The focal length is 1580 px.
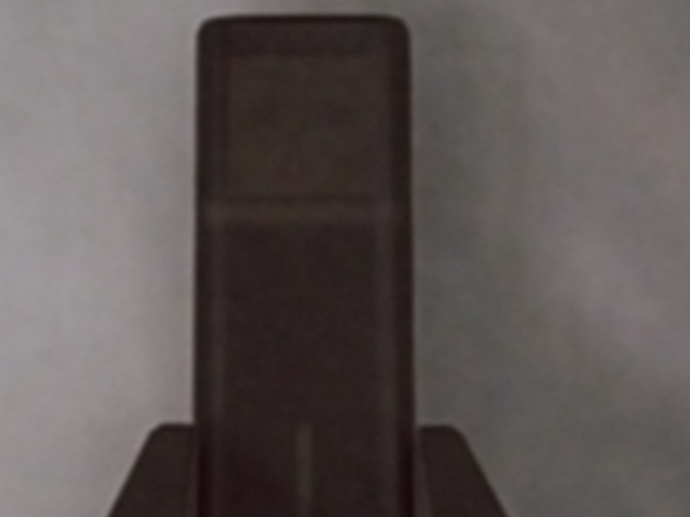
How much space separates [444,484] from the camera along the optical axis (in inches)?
4.46

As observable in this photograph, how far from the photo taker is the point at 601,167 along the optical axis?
0.560 feet

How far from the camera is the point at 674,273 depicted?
0.558 feet

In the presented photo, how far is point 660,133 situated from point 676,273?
15 mm

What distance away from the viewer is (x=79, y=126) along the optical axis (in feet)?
0.557

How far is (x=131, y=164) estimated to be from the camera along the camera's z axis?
6.68 inches

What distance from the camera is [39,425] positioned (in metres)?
0.168

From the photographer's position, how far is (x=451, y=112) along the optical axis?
0.561 ft

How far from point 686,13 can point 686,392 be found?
1.61 inches

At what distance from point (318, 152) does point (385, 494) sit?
28 mm

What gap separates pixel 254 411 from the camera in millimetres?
124

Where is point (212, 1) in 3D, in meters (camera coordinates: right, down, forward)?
(-0.014, -0.028, 0.171)

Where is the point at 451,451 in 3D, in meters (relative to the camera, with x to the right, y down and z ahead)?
(0.008, 0.014, 0.118)
